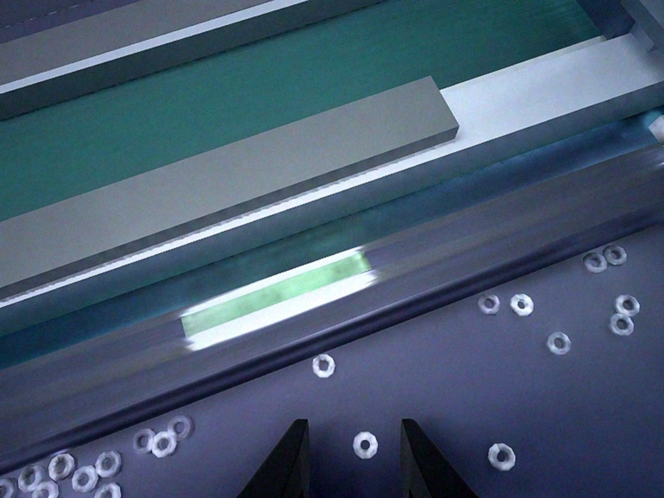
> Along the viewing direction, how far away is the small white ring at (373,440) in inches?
That's 4.3 inches.
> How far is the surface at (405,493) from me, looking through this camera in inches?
The surface at (405,493) sits about 3.7 inches away.
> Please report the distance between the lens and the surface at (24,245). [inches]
4.5 inches or so.
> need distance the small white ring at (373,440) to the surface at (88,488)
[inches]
Around 2.9 inches.
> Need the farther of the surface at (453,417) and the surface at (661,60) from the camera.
Probably the surface at (661,60).
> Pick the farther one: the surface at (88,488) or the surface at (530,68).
The surface at (530,68) lies farther out.
